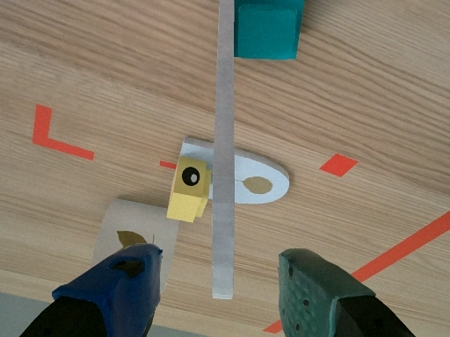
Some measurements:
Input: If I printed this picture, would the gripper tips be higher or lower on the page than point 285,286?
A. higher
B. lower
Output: A
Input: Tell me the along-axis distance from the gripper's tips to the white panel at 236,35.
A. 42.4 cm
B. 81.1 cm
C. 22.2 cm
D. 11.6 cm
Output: D
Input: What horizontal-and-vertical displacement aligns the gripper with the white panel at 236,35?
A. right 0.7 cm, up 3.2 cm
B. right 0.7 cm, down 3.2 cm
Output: A
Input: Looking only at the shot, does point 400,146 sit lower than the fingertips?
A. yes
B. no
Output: B
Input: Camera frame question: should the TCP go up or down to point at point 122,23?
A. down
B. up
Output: B
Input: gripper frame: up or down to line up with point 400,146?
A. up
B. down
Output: B
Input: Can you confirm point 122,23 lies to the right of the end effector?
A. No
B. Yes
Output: A
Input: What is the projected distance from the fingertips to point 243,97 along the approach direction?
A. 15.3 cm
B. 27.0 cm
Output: A
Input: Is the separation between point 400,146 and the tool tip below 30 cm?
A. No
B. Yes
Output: B
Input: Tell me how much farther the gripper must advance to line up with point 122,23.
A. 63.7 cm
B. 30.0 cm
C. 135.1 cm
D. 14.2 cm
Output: D
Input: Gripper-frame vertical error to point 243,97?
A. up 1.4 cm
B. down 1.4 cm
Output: B
